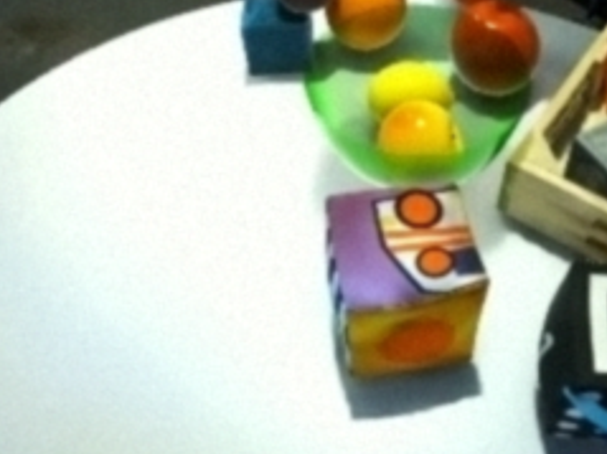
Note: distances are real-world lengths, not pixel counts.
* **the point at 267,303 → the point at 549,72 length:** 31.4 centimeters
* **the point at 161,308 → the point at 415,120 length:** 20.9 centimeters
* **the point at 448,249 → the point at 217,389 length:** 16.7 centimeters
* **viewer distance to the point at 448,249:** 33.7 centimeters
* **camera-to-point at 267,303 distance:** 42.2 centimeters
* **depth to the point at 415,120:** 40.9 centimeters
